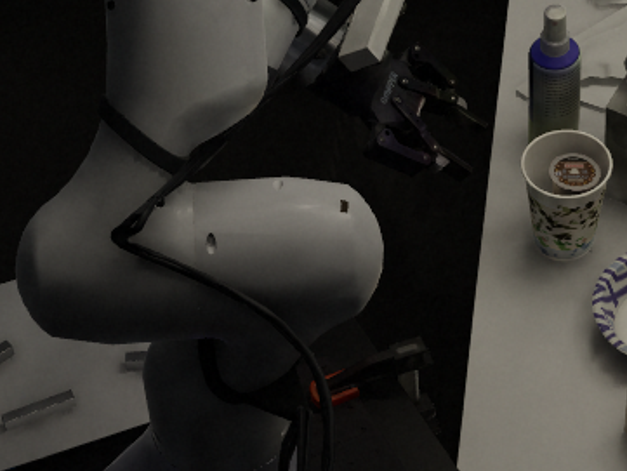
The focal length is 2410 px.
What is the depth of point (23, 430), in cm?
207.5
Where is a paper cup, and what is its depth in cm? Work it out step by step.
Pixel: (565, 228)
Opposite edges: (567, 130), (567, 260)
Size in the image = 260 - 130 = 130 px
Actual size ≈ 13.1 cm
Depth = focal length × actual size / size in the image = 2410 × 13.1 / 130 = 242.9 cm
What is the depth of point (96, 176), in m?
1.667
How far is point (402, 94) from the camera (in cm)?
229.1
